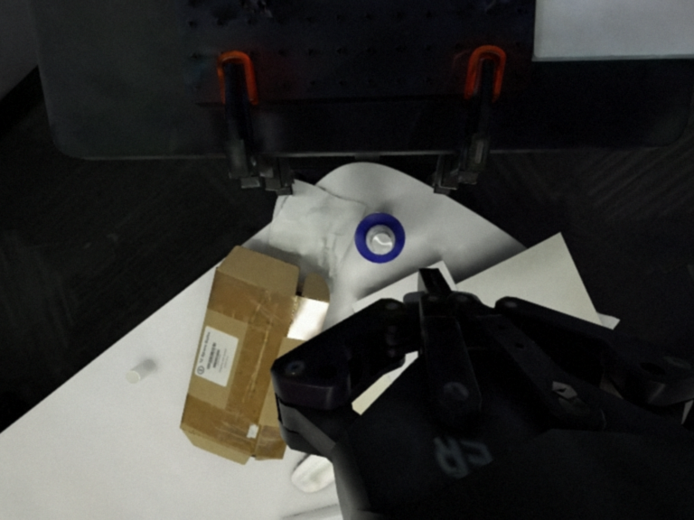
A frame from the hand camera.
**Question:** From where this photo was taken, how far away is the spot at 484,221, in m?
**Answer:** 0.404 m

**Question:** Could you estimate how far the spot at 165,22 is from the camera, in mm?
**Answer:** 275 mm

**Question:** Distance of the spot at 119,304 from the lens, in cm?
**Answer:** 128.1 cm

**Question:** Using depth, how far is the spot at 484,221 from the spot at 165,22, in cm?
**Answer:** 41.7 cm

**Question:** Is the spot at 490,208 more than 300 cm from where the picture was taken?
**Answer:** No

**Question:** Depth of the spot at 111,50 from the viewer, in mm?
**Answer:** 285 mm

